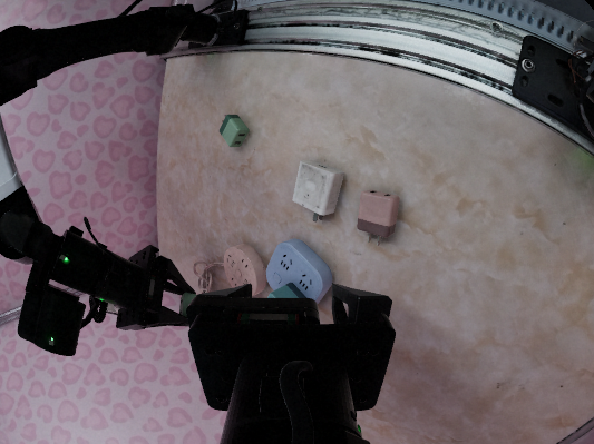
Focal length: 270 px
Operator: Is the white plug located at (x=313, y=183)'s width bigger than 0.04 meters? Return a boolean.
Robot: true
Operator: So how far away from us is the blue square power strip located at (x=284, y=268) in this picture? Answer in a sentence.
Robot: The depth is 0.398 meters.
